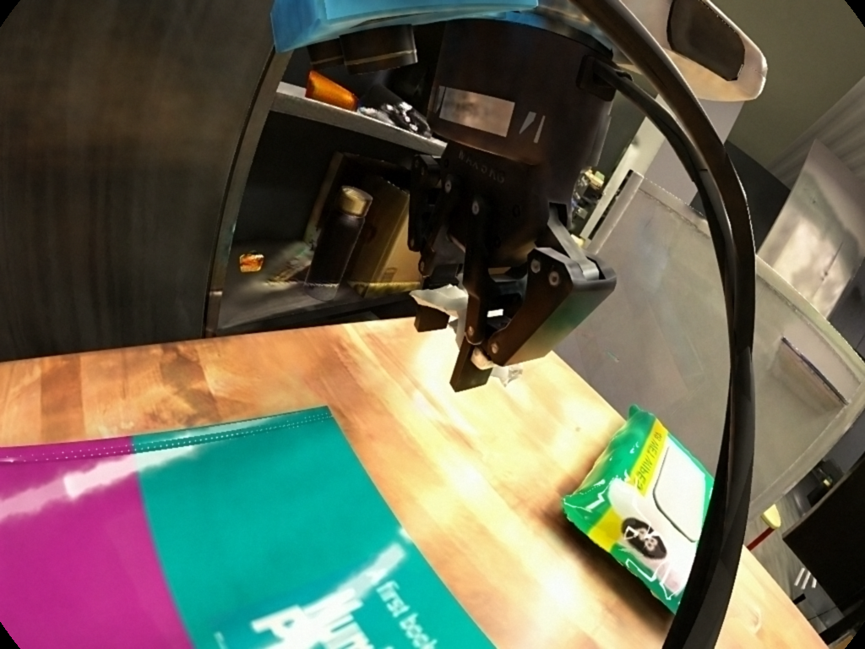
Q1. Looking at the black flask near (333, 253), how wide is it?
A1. 68 millimeters

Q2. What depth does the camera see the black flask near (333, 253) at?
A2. Roughly 665 millimeters.

